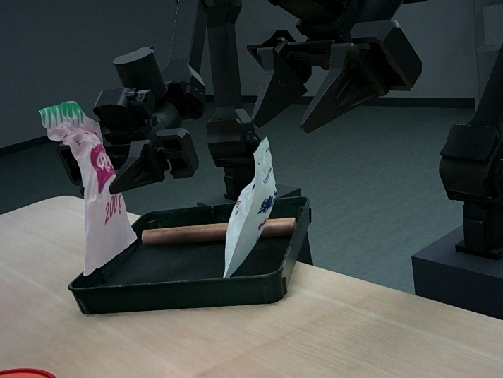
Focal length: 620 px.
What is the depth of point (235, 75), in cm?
108.2
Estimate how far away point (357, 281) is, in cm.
75.0
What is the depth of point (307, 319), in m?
0.69
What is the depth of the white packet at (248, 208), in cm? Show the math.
Real size ≈ 4.6 cm
Opposite edges: (235, 203), (269, 216)
Size in pixels = √((269 − 235)² + (216 − 203)²) = 36 px
Distance = focal length × real size / size in pixels = 620 × 4.6 / 36 = 79.2 cm
